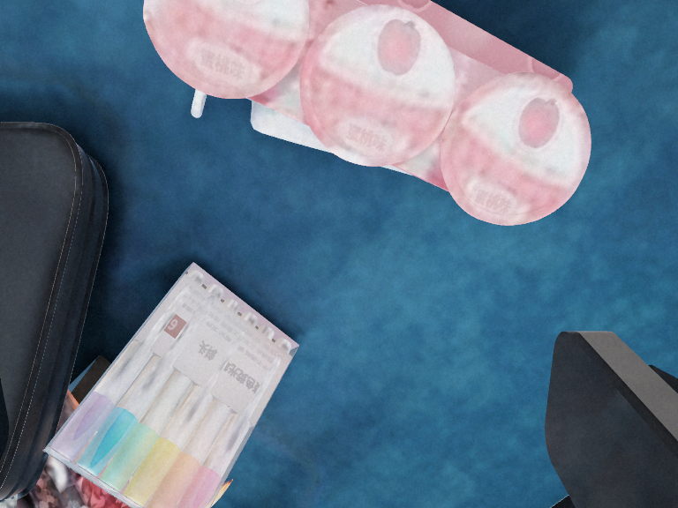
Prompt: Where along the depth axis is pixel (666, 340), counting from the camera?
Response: ~0.412 metres.

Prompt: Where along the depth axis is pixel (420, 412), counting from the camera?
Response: ~0.428 metres.

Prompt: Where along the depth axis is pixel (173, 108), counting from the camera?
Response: ~0.355 metres.

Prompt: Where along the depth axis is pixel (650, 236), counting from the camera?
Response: ~0.386 metres.

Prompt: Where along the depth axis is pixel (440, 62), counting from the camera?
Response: ~0.265 metres.

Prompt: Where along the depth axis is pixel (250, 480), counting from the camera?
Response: ~0.445 metres.

